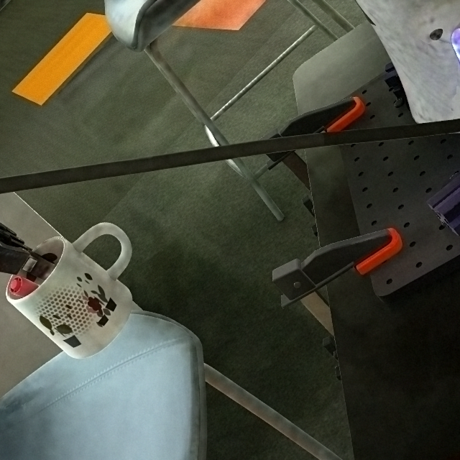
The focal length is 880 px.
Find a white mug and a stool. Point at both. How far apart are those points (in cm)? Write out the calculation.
White mug: at (98, 302), depth ≈ 92.2 cm
Stool: at (139, 33), depth ≈ 200.3 cm
Offset across the image ≈ 52.2 cm
Depth offset = 200.3 - 92.2 = 108.1 cm
Total distance = √(offset across the image² + depth offset²) = √(52.2² + 108.1²) = 120.0 cm
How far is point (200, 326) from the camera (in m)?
2.207
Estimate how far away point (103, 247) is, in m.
2.853
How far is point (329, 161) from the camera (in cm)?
85.6
